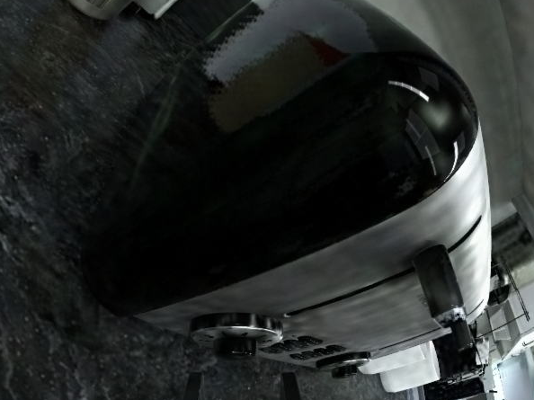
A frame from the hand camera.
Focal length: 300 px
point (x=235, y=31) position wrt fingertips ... left: 0.4 cm, then up: 19.7 cm, then forward: 4.6 cm
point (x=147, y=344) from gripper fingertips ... 5.9 cm
